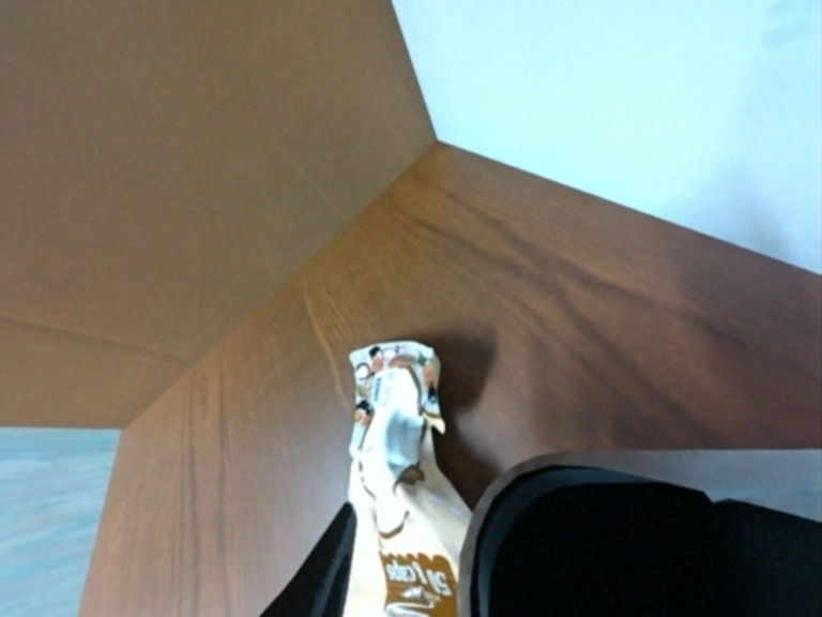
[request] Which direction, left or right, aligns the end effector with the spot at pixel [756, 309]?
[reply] That's right.
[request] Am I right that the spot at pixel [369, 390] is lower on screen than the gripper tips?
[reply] No.
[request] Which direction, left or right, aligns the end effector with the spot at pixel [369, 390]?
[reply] That's left.
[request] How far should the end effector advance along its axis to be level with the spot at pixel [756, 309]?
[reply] 9.3 cm along the approach axis.
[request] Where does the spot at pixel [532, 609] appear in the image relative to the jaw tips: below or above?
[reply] The spot at pixel [532, 609] appears below the jaw tips in the image.
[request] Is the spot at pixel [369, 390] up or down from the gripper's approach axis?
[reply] Move down.
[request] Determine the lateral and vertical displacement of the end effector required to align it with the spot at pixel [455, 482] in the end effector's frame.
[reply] Go 1.8 cm right and 8.8 cm down.
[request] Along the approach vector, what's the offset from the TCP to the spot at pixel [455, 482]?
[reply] 8.8 cm or so.
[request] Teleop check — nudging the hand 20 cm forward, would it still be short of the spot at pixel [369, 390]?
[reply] no
